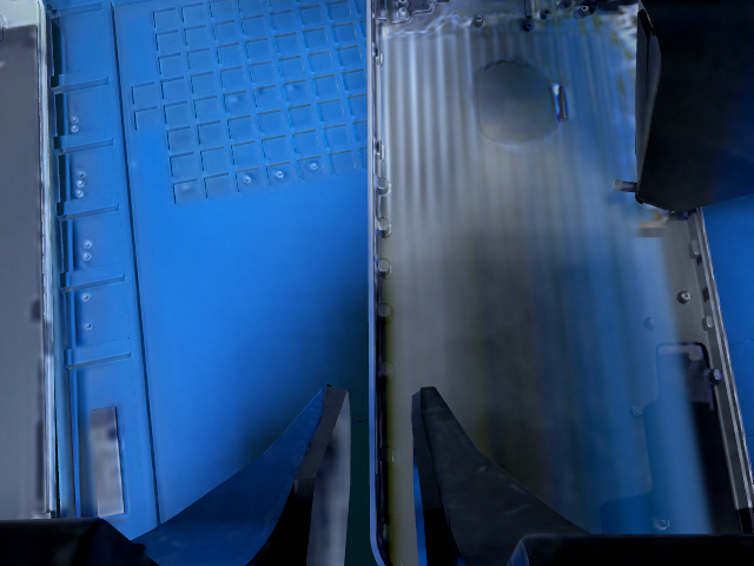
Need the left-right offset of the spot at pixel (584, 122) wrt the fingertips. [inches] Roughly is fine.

2 inches to the right.

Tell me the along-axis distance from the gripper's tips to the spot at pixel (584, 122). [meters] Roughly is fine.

~0.08 meters.

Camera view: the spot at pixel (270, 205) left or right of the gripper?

Left.

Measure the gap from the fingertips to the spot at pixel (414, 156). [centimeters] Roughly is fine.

~7 centimeters.

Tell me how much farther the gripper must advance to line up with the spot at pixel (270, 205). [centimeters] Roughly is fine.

~6 centimeters.

